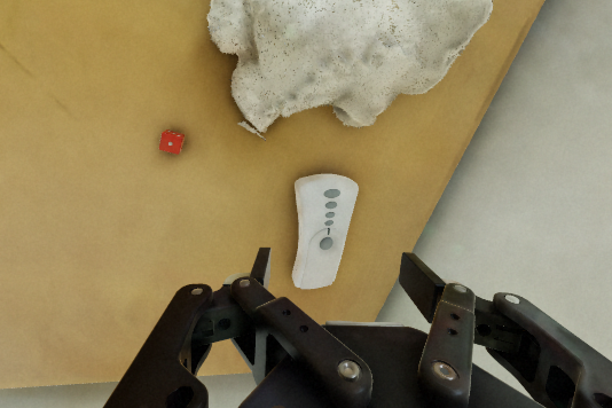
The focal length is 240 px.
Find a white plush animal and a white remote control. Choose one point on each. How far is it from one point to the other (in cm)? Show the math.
White plush animal: pixel (361, 60), depth ~ 14.5 cm
White remote control: pixel (338, 197), depth ~ 22.8 cm
Difference across the image ~ 8.8 cm
Depth difference = 22.8 - 14.5 = 8.3 cm
Total distance = sqrt(difference across the image**2 + depth difference**2) = sqrt(8.8**2 + 8.3**2) = 12.1 cm
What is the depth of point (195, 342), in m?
0.10
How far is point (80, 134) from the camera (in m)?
0.18
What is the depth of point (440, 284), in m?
0.12
